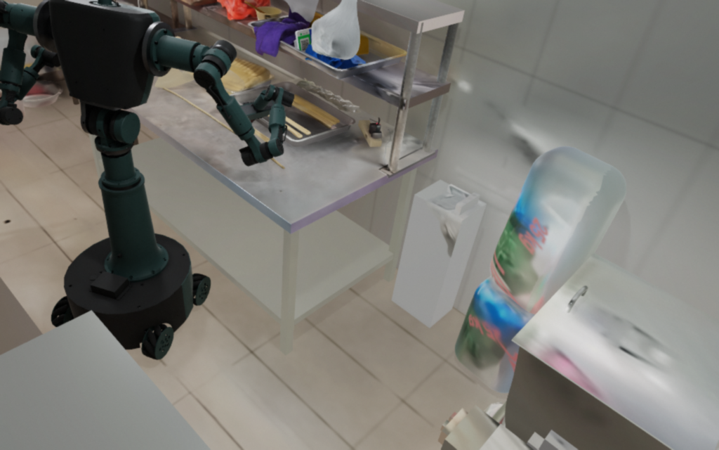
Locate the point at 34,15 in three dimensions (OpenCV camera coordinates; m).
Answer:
(-1.016, -0.652, 1.654)

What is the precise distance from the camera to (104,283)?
2.060 m

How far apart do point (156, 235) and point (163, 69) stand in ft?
2.985

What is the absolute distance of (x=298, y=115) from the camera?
235.5 centimetres

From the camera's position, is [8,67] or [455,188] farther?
[455,188]

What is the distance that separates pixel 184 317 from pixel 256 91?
1059 millimetres

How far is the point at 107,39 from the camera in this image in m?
1.615

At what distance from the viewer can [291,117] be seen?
7.665ft

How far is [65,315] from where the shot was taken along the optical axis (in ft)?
7.013

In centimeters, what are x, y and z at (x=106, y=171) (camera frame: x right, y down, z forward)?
(-91.3, -19.1, 191.0)

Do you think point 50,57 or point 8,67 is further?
point 50,57

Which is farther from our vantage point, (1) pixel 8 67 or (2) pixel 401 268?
(2) pixel 401 268

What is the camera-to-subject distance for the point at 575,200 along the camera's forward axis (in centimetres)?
167.4

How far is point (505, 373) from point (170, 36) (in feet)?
5.710

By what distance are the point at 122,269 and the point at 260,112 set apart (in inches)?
33.06

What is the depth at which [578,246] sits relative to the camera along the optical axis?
5.729ft

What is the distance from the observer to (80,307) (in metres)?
2.011
